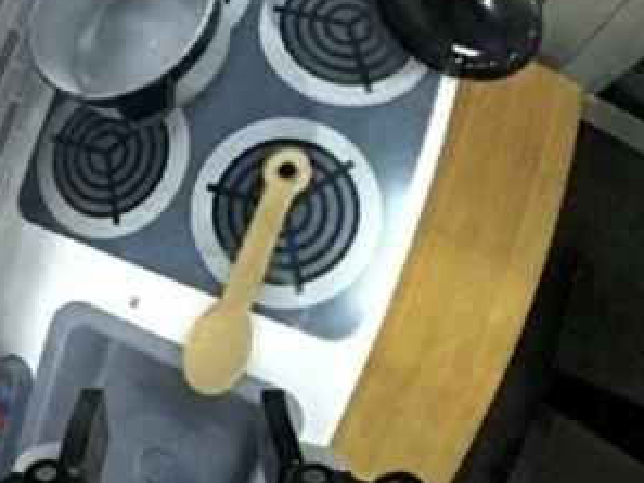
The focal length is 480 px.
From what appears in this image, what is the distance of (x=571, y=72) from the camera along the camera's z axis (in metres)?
0.97

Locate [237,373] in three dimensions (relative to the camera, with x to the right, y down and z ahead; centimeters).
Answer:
(-4.9, 7.9, 27.4)

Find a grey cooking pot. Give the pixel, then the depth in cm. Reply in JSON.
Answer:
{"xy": [118, 50], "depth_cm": 29.8}

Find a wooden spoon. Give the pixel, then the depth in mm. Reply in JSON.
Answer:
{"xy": [215, 328], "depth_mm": 274}

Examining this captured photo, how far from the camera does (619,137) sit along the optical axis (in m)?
1.13

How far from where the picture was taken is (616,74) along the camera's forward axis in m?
0.88

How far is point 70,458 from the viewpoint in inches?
3.71

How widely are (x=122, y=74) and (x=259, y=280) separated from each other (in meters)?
0.17

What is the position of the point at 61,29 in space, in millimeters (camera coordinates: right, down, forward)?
(-170, -154, 275)

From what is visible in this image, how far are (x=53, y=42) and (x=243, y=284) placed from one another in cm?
20.9

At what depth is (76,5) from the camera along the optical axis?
280 mm

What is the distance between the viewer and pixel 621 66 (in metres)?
0.85

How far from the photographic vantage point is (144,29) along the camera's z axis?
0.30 meters

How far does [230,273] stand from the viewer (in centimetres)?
27.7
